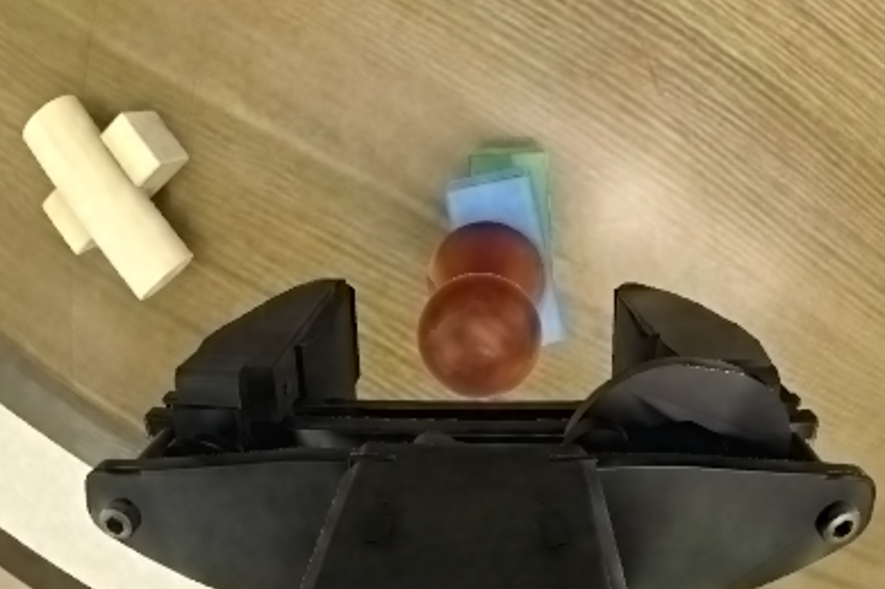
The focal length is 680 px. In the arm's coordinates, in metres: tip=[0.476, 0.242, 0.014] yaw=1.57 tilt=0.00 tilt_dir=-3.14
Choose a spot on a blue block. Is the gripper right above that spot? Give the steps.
Blue block: at (488, 196)
Spot straight below the gripper: (485, 306)
Error right in the image ≈ -0.001 m
Error up in the image ≈ 0.016 m
Image right, in the arm's axes = (cos(yaw), sin(yaw)) = (cos(1.57), sin(1.57)) = (0.001, 1.000)
Image up, in the arm's axes = (-sin(yaw), cos(yaw)) = (-1.000, 0.001)
Move = error right · image right + error up · image up = -0.001 · (0.001, 1.000) + 0.016 · (-1.000, 0.001) = (-0.016, -0.001) m
New position = tip + move = (0.476, 0.242) + (-0.016, -0.001) = (0.460, 0.241) m
Distance to move = √((-0.016)² + (-0.001)²) = 0.016 m
Lined up (within 0.02 m)? 0.016 < 0.02, so yes
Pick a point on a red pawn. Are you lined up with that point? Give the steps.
Red pawn: at (490, 269)
Spot straight below the gripper: (485, 306)
Error right in the image ≈ 0.001 m
Error up in the image ≈ -0.001 m
Image right, in the arm's axes = (cos(yaw), sin(yaw)) = (cos(1.57), sin(1.57)) = (0.001, 1.000)
Image up, in the arm's axes = (-sin(yaw), cos(yaw)) = (-1.000, 0.001)
Move = error right · image right + error up · image up = 0.001 · (0.001, 1.000) + (-0.001) · (-1.000, 0.001) = (0.001, 0.001) m
New position = tip + move = (0.476, 0.242) + (0.001, 0.001) = (0.477, 0.243) m
Distance to move = √(0.001² + 0.001²) = 0.001 m
Lined up (within 0.02 m)? 0.001 < 0.02, so yes
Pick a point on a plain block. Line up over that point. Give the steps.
Plain block: at (155, 151)
Spot straight below the gripper: (485, 306)
Error right in the image ≈ -0.136 m
Error up in the image ≈ 0.032 m
Image right, in the arm's axes = (cos(yaw), sin(yaw)) = (cos(1.57), sin(1.57)) = (0.001, 1.000)
Image up, in the arm's axes = (-sin(yaw), cos(yaw)) = (-1.000, 0.001)
Move = error right · image right + error up · image up = -0.136 · (0.001, 1.000) + 0.032 · (-1.000, 0.001) = (-0.032, -0.136) m
New position = tip + move = (0.476, 0.242) + (-0.032, -0.136) = (0.444, 0.106) m
Distance to move = √((-0.032)² + (-0.136)²) = 0.140 m
Lined up before moving (within 0.02 m)? 0.140 ≥ 0.02, so no
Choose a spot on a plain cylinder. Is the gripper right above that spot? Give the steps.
Plain cylinder: at (58, 139)
Spot straight below the gripper: (485, 306)
Error right in the image ≈ -0.175 m
Error up in the image ≈ 0.041 m
Image right, in the arm's axes = (cos(yaw), sin(yaw)) = (cos(1.57), sin(1.57)) = (0.001, 1.000)
Image up, in the arm's axes = (-sin(yaw), cos(yaw)) = (-1.000, 0.001)
Move = error right · image right + error up · image up = -0.175 · (0.001, 1.000) + 0.041 · (-1.000, 0.001) = (-0.041, -0.175) m
New position = tip + move = (0.476, 0.242) + (-0.041, -0.175) = (0.435, 0.067) m
Distance to move = √((-0.041)² + (-0.175)²) = 0.180 m
Lined up (within 0.02 m)? 0.180 ≥ 0.02, so no
